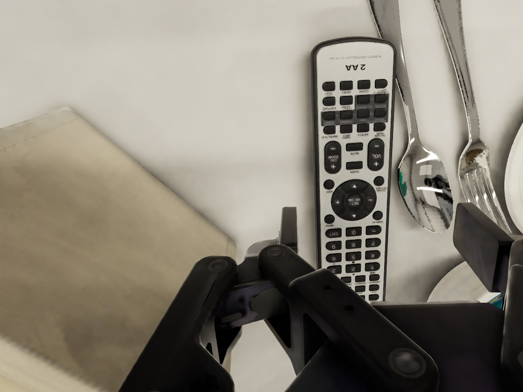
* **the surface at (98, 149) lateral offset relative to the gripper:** Left: 15.1 centimetres
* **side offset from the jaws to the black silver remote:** Left: 0.7 centimetres
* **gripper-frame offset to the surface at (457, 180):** Right: 8.2 centimetres, down: 1.7 centimetres, forward: 9.5 centimetres
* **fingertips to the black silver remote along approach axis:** 5.8 centimetres
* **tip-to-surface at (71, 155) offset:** Left: 15.0 centimetres, up: 2.5 centimetres, forward: 1.3 centimetres
